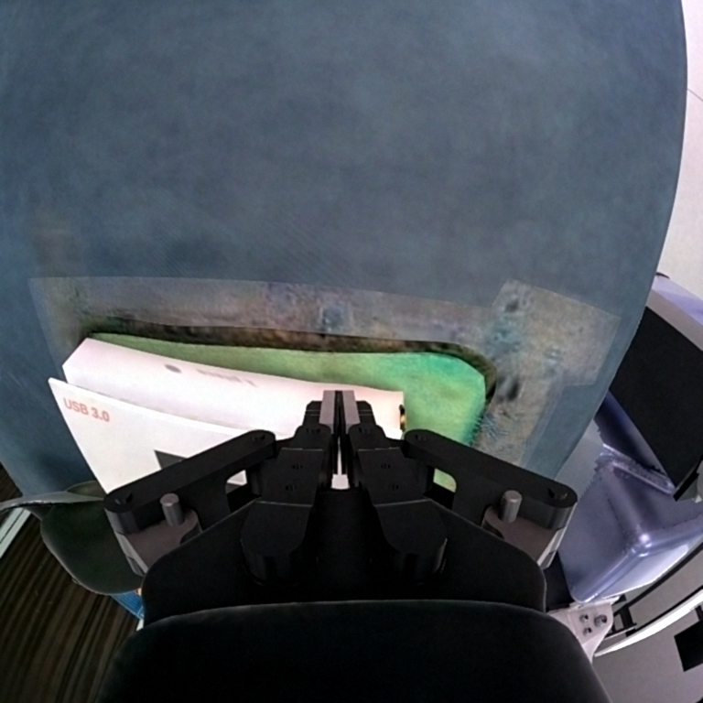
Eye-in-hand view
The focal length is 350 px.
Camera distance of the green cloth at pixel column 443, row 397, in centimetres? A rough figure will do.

Around 20 cm.

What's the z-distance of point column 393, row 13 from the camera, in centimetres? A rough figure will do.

Roughly 10 cm from the viewpoint.

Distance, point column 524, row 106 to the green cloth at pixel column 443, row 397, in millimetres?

Roughly 159 mm.

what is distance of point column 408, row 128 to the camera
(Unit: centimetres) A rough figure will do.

Its depth is about 13 cm.

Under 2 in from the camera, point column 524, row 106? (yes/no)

no

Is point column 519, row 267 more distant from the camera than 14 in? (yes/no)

no

